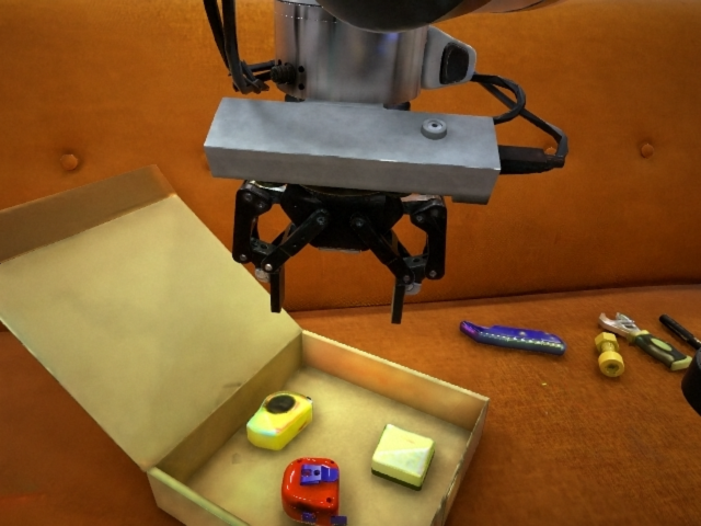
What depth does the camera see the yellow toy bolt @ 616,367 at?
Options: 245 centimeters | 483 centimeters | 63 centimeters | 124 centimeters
63 centimeters
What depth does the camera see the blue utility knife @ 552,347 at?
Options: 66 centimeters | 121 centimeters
66 centimeters
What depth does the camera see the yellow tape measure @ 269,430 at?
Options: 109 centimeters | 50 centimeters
50 centimeters
